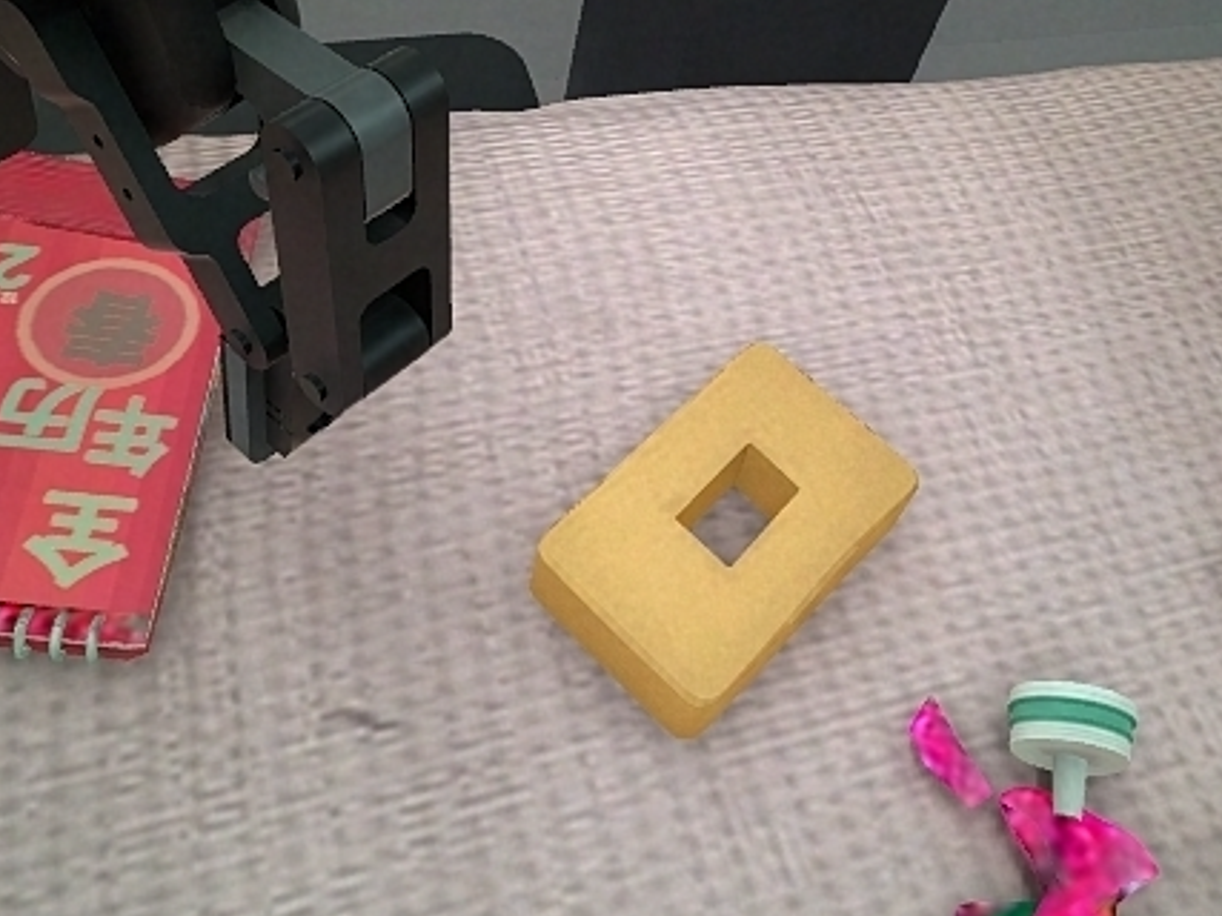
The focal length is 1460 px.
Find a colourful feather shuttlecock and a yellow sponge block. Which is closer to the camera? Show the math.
Colourful feather shuttlecock: pixel (1091, 883), depth ≈ 41.5 cm
Yellow sponge block: pixel (822, 470), depth ≈ 46.4 cm
Compare the depths: 41.5 < 46.4
Closer to the camera: colourful feather shuttlecock
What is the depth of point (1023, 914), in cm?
41.8
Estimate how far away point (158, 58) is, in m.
0.207
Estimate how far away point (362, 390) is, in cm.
23.3
